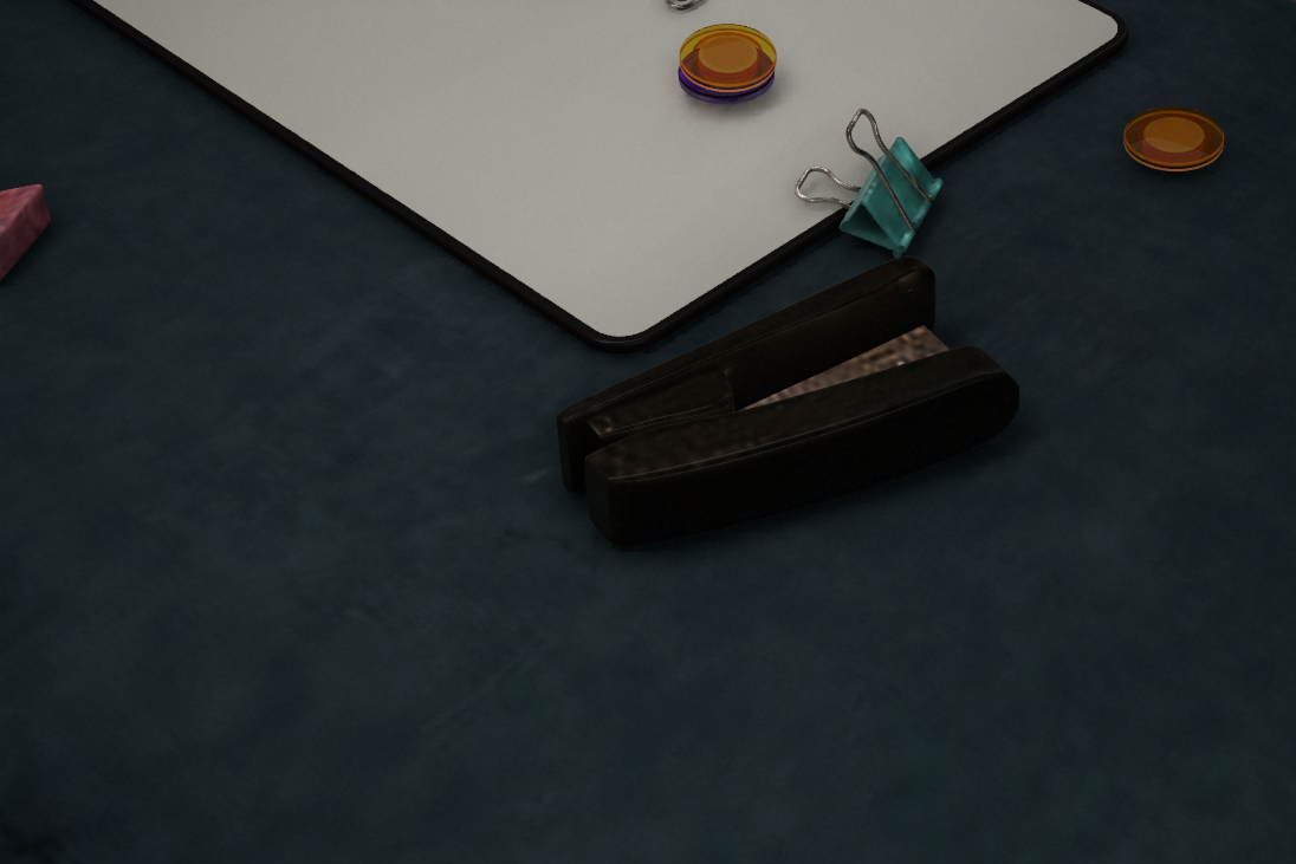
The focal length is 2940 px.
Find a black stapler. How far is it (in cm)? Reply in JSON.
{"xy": [763, 390], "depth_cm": 80.1}
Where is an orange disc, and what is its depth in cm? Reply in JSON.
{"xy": [706, 62], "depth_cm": 90.6}
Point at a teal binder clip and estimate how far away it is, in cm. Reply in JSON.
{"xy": [889, 180], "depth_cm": 86.0}
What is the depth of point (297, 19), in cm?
95.7
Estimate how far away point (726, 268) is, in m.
0.851
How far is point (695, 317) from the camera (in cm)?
84.0
